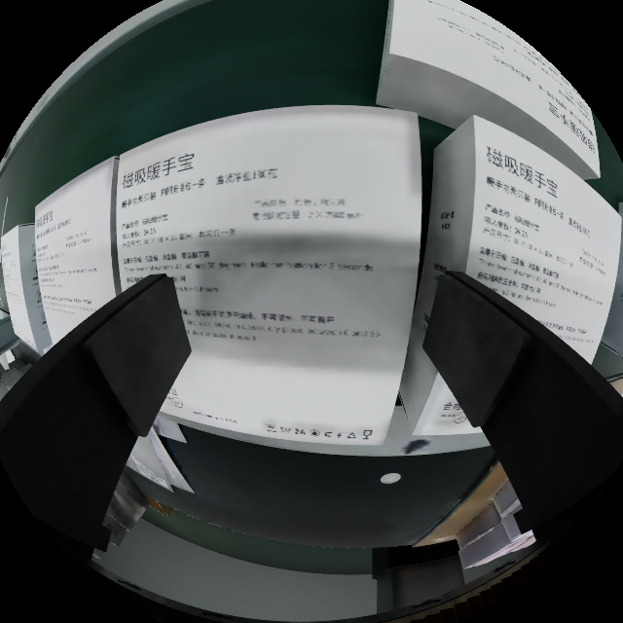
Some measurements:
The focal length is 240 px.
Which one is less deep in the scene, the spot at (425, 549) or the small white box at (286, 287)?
The small white box at (286, 287).

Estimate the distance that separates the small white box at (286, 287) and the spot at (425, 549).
54.4cm.

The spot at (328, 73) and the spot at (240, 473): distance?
30.6cm.

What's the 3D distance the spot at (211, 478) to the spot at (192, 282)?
22.8cm.

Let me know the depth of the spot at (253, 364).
8.5cm.

